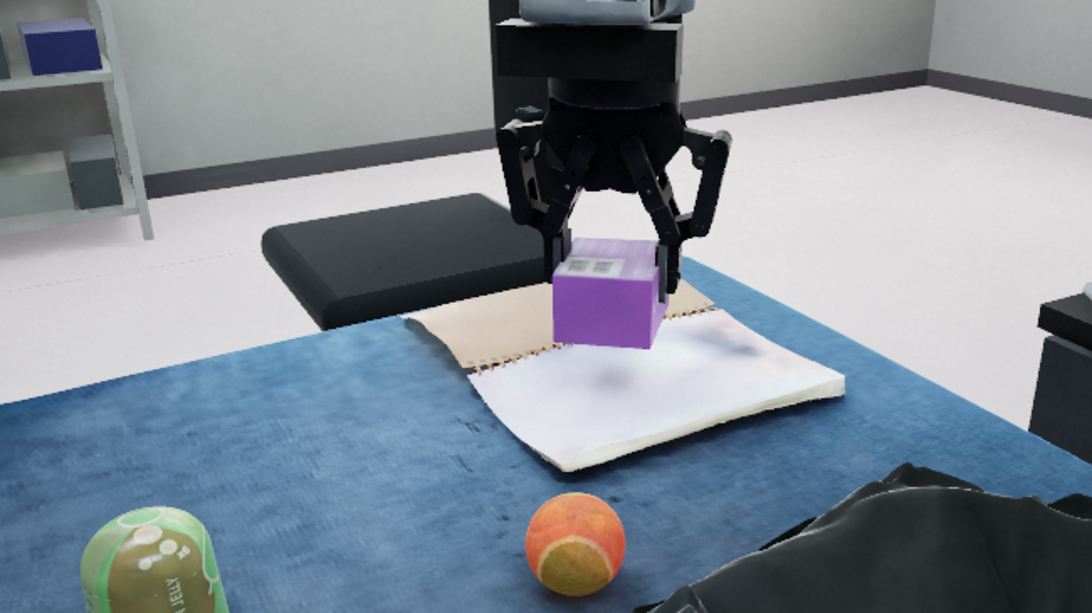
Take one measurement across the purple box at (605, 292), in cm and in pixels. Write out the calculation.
Real size ≈ 6.2 cm
Endpoints: (552, 290), (658, 295)
Size in the image = √((658 − 552)² + (295 − 290)²) = 106 px
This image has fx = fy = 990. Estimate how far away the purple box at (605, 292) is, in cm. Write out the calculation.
Distance = focal length × real size / size in the image = 990 × 6.2 / 106 = 57.9 cm
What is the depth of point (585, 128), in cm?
57.0
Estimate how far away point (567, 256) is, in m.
0.611
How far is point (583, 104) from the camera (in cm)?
54.1
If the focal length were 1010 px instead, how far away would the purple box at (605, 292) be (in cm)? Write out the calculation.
Distance = focal length × real size / size in the image = 1010 × 6.2 / 106 = 59.1 cm
